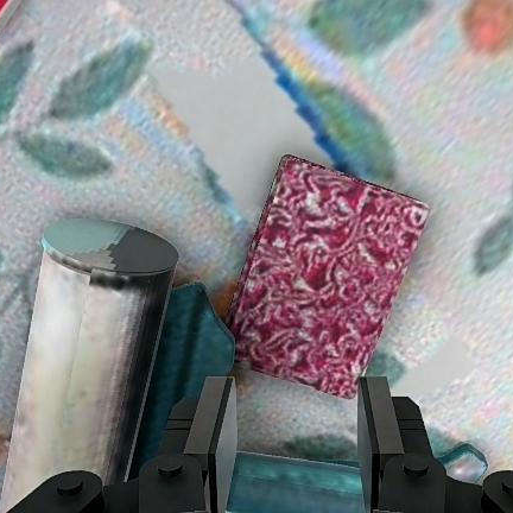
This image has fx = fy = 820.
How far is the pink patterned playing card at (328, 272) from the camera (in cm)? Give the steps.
Physical size ≈ 8.6 cm
Endpoints: (292, 382), (359, 181)
Apparent size = √((359 - 292)² + (382 - 181)²) = 212 px
Depth = focal length · physical size / apparent size = 820 · 8.6 / 212 = 33.3 cm
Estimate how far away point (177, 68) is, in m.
0.30
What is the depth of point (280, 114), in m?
0.31
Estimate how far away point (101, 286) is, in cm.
27.5
